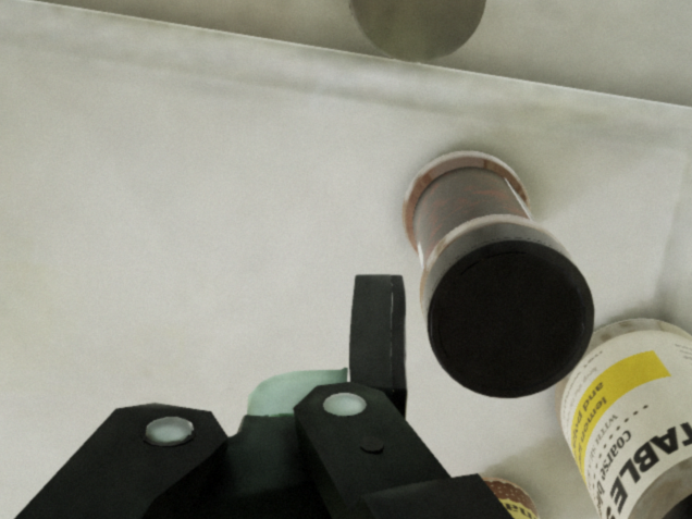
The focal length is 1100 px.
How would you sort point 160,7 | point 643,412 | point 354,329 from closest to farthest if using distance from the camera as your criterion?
point 354,329 < point 643,412 < point 160,7

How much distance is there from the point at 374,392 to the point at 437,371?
326 millimetres

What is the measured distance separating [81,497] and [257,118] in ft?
1.04

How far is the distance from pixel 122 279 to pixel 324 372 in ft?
1.00

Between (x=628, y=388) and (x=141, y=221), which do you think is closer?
(x=628, y=388)

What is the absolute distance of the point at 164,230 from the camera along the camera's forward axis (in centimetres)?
42.7

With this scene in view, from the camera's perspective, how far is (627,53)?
0.45m

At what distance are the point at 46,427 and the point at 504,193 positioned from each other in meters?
0.21

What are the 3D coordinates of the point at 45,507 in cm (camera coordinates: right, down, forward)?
(-2.8, 2.3, 10.4)

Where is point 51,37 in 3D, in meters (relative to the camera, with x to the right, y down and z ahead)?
(-0.107, -0.081, 0.404)

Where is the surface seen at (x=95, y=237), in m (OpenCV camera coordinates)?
(-0.096, -0.009, 0.427)

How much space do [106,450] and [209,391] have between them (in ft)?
1.11

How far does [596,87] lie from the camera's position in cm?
45.3

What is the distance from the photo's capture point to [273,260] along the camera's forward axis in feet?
1.42

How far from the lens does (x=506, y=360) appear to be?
1.042ft

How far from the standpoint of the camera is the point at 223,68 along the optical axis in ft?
1.34

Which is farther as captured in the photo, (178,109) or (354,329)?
(178,109)

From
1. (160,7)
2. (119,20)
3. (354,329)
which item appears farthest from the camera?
(160,7)

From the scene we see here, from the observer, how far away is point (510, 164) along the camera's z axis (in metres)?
0.42

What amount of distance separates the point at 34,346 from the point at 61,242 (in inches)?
1.78

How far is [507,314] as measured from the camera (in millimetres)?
313

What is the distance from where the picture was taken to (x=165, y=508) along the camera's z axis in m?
0.11
